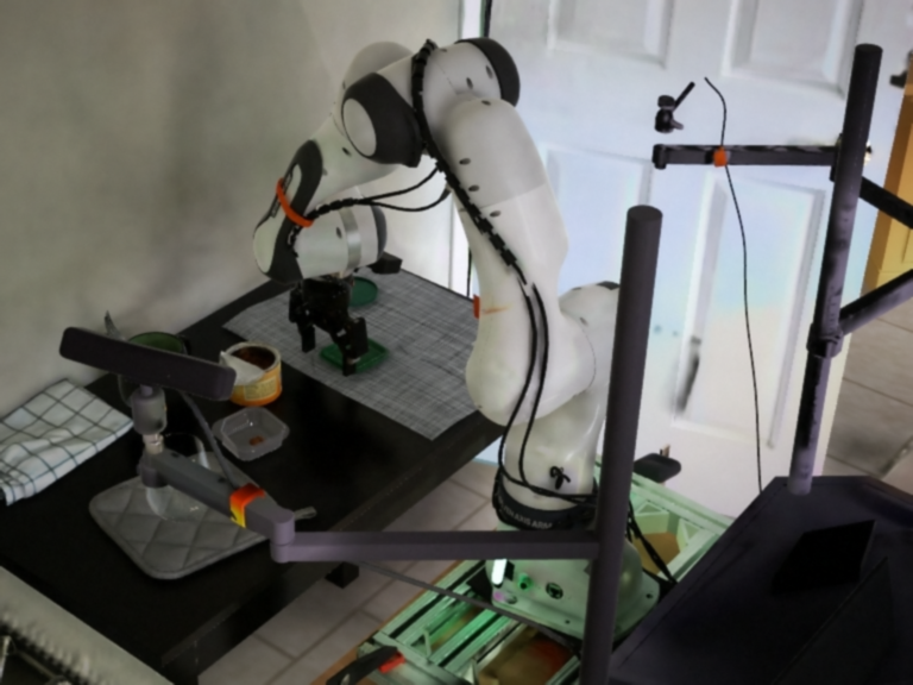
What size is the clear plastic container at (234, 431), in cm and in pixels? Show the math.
True span ≈ 8.7 cm
Edge pixels: (223, 445), (279, 419)
Apparent span = √((279 − 223)² + (445 − 419)²) = 62 px
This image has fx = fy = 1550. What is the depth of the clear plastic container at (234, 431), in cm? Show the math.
Depth = focal length × true span / apparent span = 1550 × 8.7 / 62 = 217.5 cm
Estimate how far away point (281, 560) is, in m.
1.401
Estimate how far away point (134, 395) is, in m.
1.432
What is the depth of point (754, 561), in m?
1.851
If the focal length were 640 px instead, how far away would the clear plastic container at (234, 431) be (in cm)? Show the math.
Depth = focal length × true span / apparent span = 640 × 8.7 / 62 = 89.8 cm
